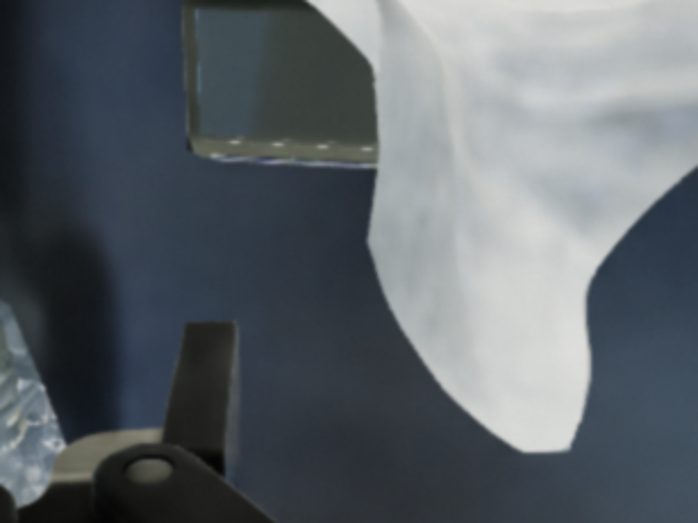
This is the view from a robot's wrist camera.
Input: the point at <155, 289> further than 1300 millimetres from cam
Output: No.
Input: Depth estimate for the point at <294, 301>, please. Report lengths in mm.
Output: 742 millimetres.
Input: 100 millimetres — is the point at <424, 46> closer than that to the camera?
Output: No.
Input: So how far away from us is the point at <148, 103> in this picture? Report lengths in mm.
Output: 734 millimetres.
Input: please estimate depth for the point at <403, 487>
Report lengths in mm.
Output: 751 millimetres.
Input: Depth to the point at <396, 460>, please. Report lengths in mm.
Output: 749 millimetres.
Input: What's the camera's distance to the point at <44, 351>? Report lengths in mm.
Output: 769 millimetres.
